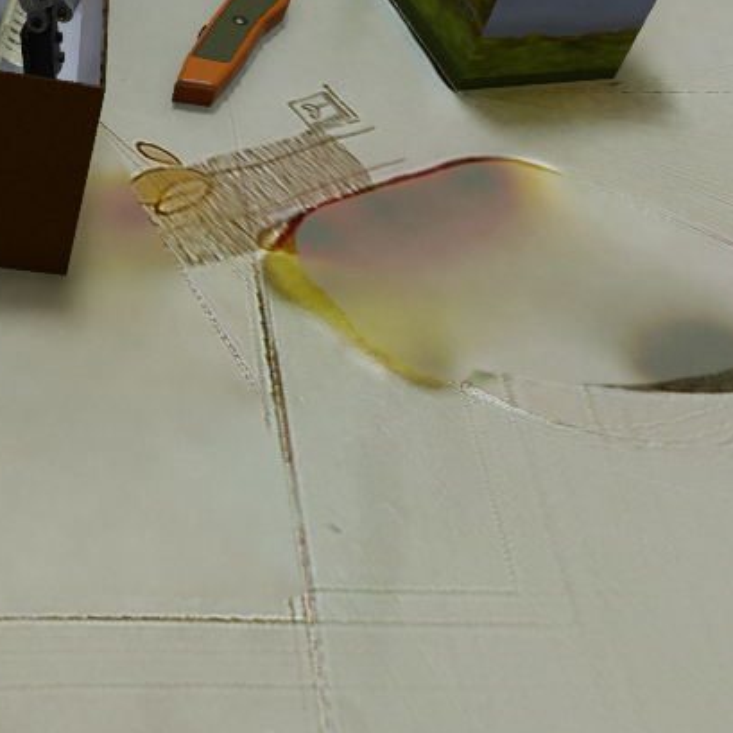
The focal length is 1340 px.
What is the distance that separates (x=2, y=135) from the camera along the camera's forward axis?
57.2 cm

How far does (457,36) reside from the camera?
2.690ft

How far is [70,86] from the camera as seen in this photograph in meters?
0.557

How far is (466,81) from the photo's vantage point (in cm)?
82.6

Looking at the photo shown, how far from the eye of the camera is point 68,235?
0.619 m

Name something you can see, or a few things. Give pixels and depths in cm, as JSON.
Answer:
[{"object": "orange utility knife", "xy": [212, 54], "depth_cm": 76.1}]

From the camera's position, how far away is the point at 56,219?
0.610 metres
